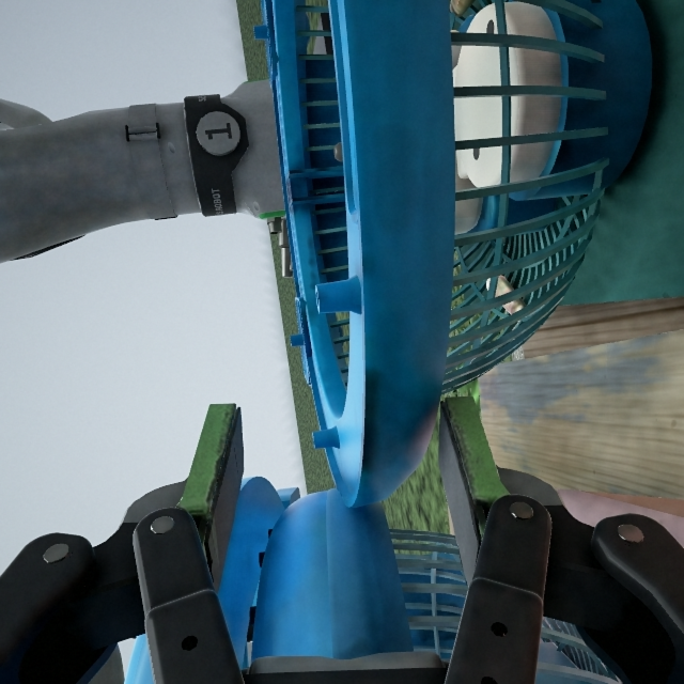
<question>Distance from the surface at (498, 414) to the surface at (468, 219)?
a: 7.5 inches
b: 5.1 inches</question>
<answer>b</answer>
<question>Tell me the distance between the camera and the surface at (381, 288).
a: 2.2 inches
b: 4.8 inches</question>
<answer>b</answer>
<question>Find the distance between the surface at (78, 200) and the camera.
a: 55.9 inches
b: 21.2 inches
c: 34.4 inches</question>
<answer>b</answer>
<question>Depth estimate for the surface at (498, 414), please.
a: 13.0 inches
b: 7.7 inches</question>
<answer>a</answer>
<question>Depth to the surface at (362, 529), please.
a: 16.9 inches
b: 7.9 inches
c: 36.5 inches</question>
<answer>b</answer>
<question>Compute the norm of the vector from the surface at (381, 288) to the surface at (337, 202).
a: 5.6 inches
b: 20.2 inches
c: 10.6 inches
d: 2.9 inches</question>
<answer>c</answer>
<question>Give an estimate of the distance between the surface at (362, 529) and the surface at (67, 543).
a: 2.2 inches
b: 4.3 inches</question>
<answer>b</answer>
